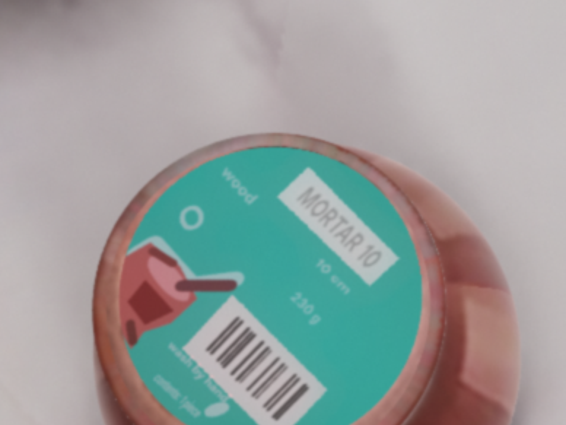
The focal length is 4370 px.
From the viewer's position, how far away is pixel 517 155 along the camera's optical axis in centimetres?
101.5

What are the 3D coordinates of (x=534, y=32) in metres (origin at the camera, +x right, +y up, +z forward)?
(0.059, 0.042, 1.019)

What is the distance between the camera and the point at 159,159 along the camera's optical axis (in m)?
1.02

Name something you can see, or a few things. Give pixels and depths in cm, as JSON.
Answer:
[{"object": "terracotta-pink container", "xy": [299, 360], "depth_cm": 90.8}]

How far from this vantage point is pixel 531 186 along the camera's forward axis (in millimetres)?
1013

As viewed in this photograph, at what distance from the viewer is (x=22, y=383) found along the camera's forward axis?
1.02 metres

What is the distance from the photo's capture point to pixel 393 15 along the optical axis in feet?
3.36

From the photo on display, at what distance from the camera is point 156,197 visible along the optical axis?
36.12 inches

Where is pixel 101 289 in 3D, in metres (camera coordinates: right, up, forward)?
(-0.038, -0.016, 0.915)

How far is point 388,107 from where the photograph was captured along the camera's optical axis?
1020 millimetres

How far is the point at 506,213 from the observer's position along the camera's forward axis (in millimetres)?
1012
